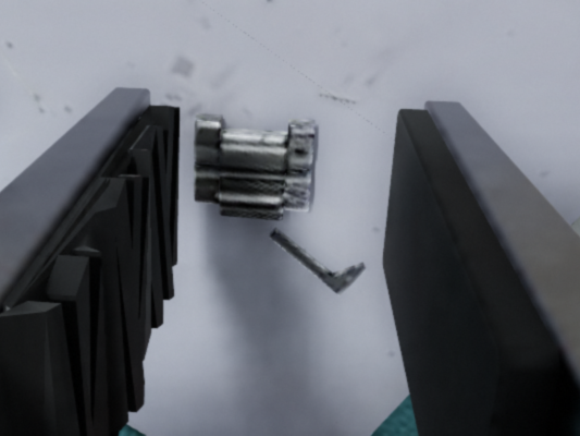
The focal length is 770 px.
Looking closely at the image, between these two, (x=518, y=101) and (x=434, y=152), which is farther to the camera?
(x=518, y=101)

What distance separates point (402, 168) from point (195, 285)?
0.057m

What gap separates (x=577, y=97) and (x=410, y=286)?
0.058 m

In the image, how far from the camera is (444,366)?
54mm

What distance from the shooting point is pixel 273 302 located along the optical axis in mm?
126

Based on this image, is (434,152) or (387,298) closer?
(434,152)

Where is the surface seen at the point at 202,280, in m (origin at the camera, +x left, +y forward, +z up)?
(0.014, 0.125, -0.010)

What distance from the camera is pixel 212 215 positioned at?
0.120 meters

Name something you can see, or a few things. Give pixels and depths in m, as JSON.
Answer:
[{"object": "silver watch band link", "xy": [281, 171], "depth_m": 0.114}]

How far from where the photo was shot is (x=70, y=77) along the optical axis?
0.112 m

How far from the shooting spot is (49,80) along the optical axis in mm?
112

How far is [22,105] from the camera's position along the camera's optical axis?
0.113m

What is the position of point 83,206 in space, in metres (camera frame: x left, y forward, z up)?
(0.015, 0.054, 0.001)

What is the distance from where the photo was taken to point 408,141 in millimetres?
74

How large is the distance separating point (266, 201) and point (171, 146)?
0.038 m

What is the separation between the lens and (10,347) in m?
0.040

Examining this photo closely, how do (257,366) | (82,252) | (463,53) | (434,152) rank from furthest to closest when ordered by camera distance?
(257,366) > (463,53) > (434,152) > (82,252)
